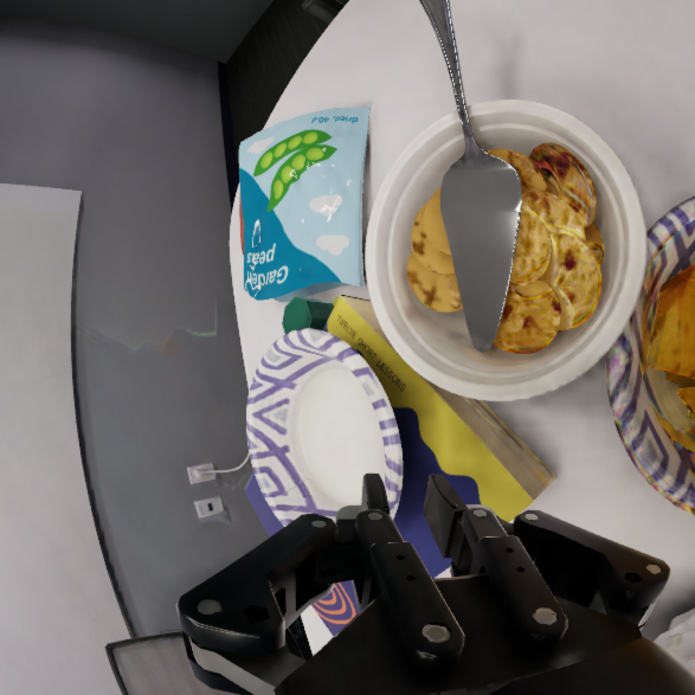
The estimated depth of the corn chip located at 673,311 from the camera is 13.1 centimetres.
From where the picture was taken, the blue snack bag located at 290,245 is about 31.6 centimetres away.
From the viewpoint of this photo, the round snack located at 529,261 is 17.3 centimetres away.
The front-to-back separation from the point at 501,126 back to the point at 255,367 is 26.3 centimetres.
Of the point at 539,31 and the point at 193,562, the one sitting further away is the point at 193,562.
